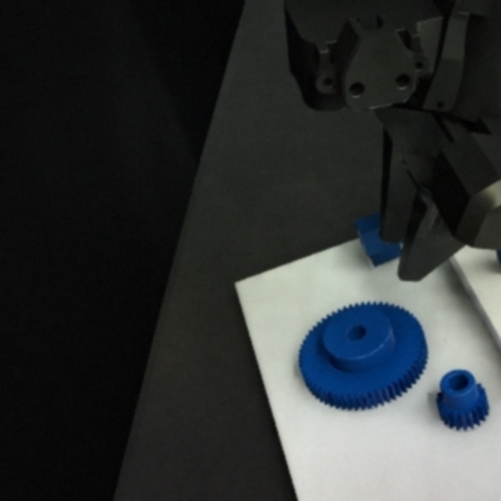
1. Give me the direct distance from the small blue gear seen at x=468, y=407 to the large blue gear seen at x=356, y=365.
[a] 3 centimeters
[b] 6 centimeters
[b] 6 centimeters
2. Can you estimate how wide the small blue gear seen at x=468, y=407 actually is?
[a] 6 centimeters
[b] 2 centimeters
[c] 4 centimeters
[b] 2 centimeters
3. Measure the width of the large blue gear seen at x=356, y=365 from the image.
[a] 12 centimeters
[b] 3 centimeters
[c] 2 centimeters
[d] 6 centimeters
[d] 6 centimeters
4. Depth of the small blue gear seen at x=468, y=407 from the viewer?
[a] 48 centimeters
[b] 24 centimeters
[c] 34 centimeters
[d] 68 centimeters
[a] 48 centimeters
